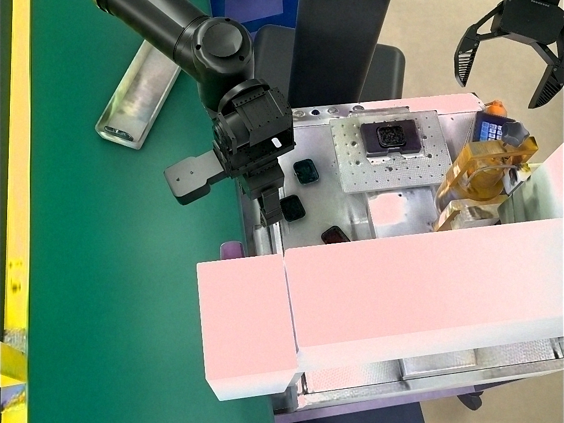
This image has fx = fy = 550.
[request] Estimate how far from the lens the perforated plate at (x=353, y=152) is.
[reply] Around 977 mm.
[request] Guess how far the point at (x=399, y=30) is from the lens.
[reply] Around 2058 mm.
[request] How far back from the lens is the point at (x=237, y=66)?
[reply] The camera is 666 mm from the point at (x=237, y=66).
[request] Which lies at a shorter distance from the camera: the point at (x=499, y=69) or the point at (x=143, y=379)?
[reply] The point at (x=143, y=379) sits closer.
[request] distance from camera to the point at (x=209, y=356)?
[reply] Somewhere near 497 mm.
